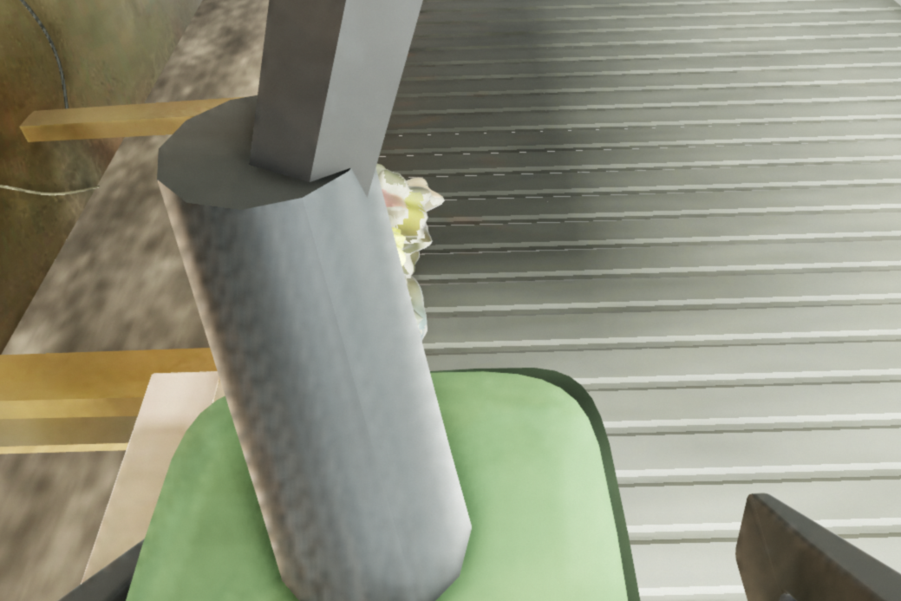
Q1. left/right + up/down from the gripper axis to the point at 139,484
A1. left: 6.7 centimeters, down: 1.1 centimeters

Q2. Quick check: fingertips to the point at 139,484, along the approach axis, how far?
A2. 2.4 centimeters

